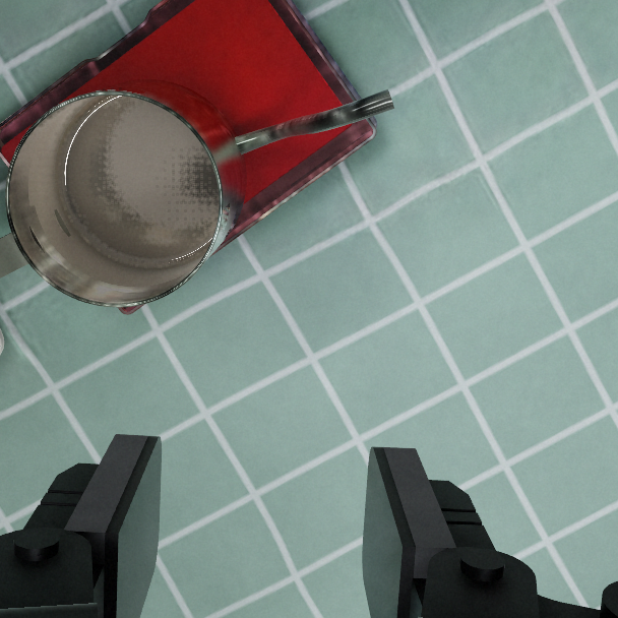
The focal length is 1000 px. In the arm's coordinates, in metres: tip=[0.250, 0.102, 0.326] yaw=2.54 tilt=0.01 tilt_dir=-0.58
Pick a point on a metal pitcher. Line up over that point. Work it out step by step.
Metal pitcher: pixel (126, 212)
Spot straight below the gripper: (280, 252)
Gap right in the image: about -0.058 m
Gap up in the image: about 0.014 m
Image right, in the arm's axes = (cos(yaw), sin(yaw)) = (cos(2.54), sin(2.54)) = (-0.824, 0.566)
Image up, in the arm's axes = (-sin(yaw), cos(yaw)) = (-0.566, -0.824)
Move = gap right * image right + gap up * image up = -0.058 * (-0.824, 0.566) + 0.014 * (-0.566, -0.824) = (0.040, -0.044) m
Goal = tip + move = (0.250, 0.102) + (0.040, -0.044) = (0.290, 0.058) m
Length of the move = sqrt(0.040^2 + (-0.044)^2) = 0.059 m
Lined up before moving (within 0.02 m)? 0.059 >= 0.02, so no
